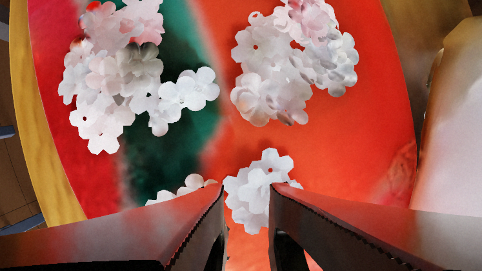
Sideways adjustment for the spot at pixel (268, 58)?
right: 1.3 cm

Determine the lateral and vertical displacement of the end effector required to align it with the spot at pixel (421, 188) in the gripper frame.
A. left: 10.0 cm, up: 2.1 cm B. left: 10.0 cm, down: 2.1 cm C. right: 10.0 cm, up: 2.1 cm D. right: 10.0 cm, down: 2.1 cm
D. right: 10.0 cm, down: 2.1 cm

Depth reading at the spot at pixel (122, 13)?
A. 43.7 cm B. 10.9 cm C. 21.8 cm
B. 10.9 cm

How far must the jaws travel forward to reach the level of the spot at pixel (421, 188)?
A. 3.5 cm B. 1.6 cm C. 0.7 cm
A. 3.5 cm

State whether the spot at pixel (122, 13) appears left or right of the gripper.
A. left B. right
A. left

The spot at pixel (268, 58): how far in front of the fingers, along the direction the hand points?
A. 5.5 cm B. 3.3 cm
A. 5.5 cm

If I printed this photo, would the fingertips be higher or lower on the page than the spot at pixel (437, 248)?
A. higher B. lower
A. higher

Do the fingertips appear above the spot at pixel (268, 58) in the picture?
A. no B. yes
A. no

